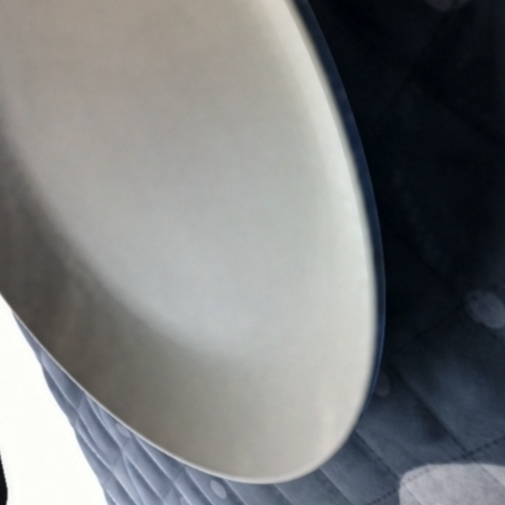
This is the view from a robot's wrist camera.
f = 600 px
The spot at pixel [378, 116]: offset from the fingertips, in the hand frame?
0.009 metres right, 0.035 metres up and 0.056 metres forward in the hand's frame.
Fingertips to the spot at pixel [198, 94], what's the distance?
I estimate 0.095 metres.
